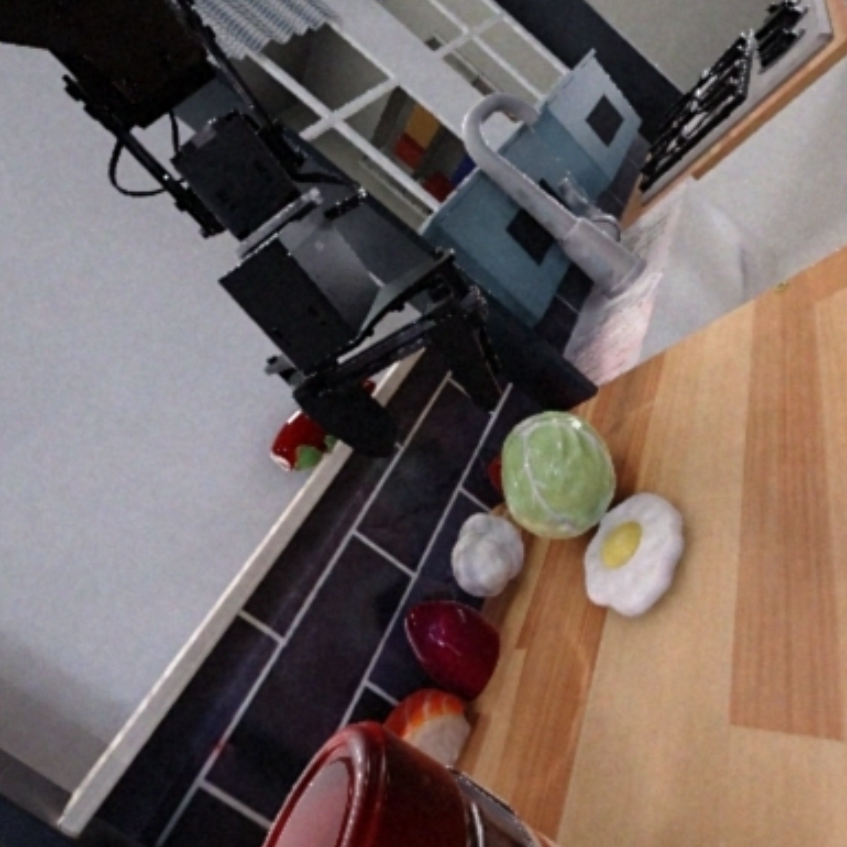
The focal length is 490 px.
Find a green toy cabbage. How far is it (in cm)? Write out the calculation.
Location: (557, 452)
Opposite edges: (543, 420), (572, 536)
Size in the image = √((572 − 543)² + (536 − 420)²) = 120 px
Physical size ≈ 5.9 cm
Distance from the camera = focal length × physical size / size in the image = 490 × 5.9 / 120 = 24.1 cm
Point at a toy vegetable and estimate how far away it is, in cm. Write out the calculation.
Location: (447, 658)
Opposite edges: (411, 608), (492, 676)
Size in the image = √((492 − 411)² + (676 − 608)²) = 106 px
Physical size ≈ 5.1 cm
Distance from the camera = focal length × physical size / size in the image = 490 × 5.1 / 106 = 23.6 cm
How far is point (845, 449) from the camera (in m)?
0.17
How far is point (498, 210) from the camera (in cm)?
46.6
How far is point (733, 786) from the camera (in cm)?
13.0
